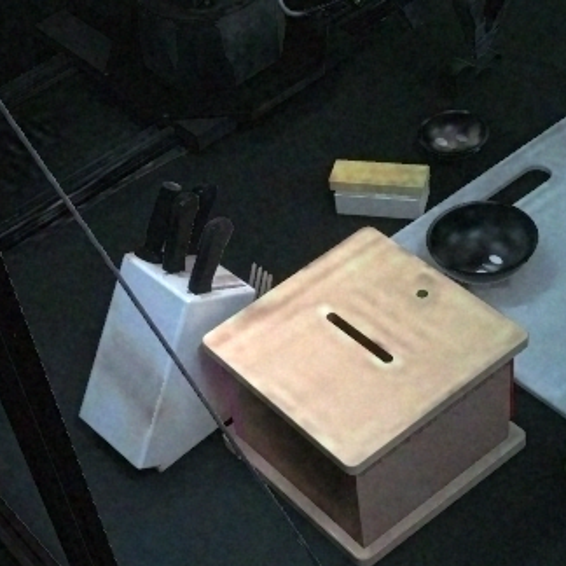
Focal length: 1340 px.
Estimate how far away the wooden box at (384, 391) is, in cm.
87.2
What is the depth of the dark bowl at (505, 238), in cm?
95.7
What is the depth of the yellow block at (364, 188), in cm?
106.9
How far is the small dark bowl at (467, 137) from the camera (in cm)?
107.9
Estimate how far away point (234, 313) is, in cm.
90.7
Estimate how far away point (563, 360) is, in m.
0.935
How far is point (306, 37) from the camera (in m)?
1.220
